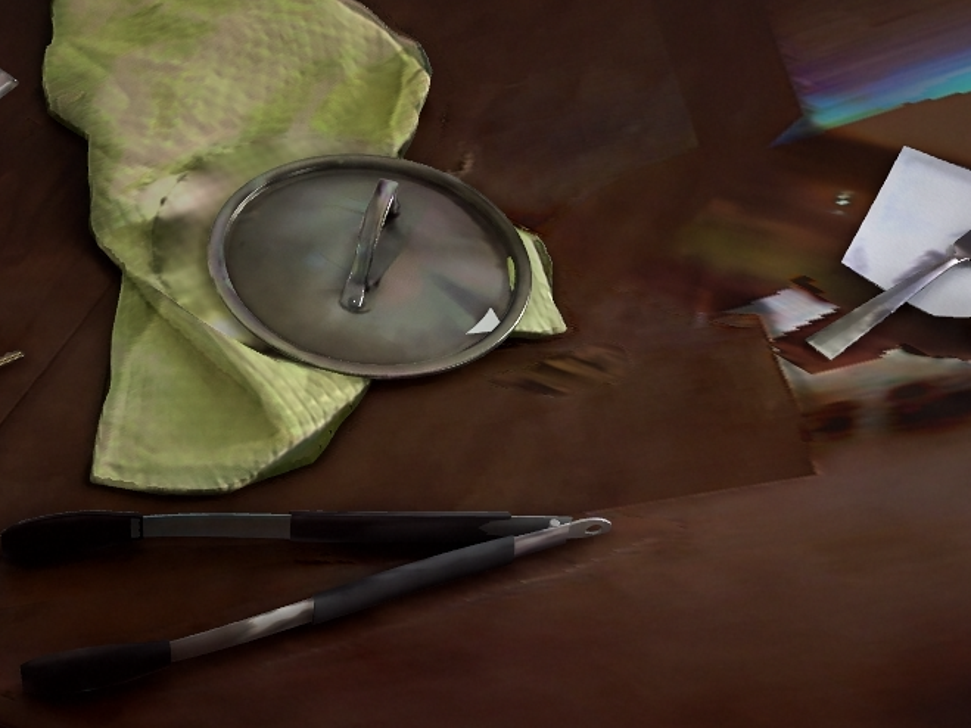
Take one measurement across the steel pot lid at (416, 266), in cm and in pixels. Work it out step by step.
Actual span ≈ 19.4 cm
Endpoints: (207, 266), (530, 266)
Apparent span = 530 − 207 = 323 px
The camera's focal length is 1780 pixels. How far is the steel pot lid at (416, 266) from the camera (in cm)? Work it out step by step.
Depth = focal length × actual span ÷ apparent span = 1780 × 19.4 ÷ 323 = 106.9 cm
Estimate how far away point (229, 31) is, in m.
1.207
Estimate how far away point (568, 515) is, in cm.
95.3
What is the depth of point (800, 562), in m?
0.942
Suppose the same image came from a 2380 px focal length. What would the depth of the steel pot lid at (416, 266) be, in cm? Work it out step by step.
Depth = focal length × actual span ÷ apparent span = 2380 × 19.4 ÷ 323 = 142.9 cm
